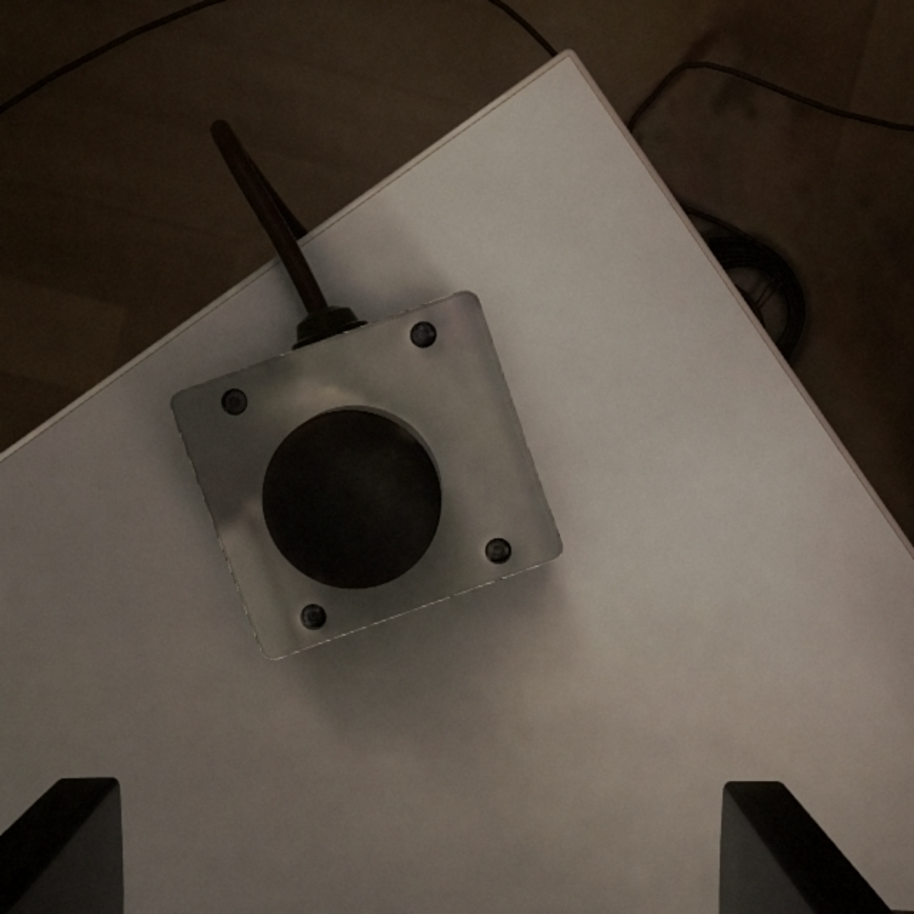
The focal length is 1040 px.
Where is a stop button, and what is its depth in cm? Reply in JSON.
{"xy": [377, 527], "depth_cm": 20.9}
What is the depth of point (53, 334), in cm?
101.9
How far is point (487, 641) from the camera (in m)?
0.316
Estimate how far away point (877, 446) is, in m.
1.049
